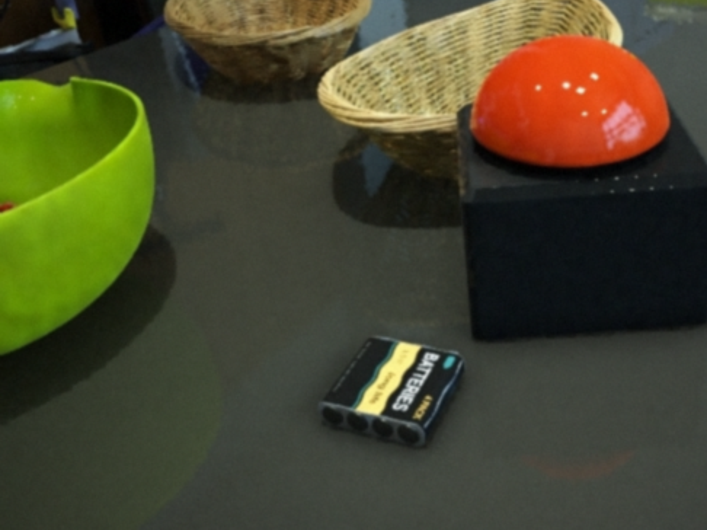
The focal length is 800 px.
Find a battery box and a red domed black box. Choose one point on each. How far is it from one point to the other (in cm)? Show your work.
Battery box: at (402, 411), depth ≈ 30.1 cm
Red domed black box: at (579, 217), depth ≈ 32.1 cm
Offset across the image ≈ 10.0 cm
Depth offset = 32.1 - 30.1 = 2.0 cm
Distance = √(offset across the image² + depth offset²) = √(10.0² + 2.0²) = 10.2 cm
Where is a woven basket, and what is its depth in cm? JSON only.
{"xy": [435, 150], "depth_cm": 44.0}
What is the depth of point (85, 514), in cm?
28.3
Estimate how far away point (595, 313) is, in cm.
34.4
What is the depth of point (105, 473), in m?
0.299
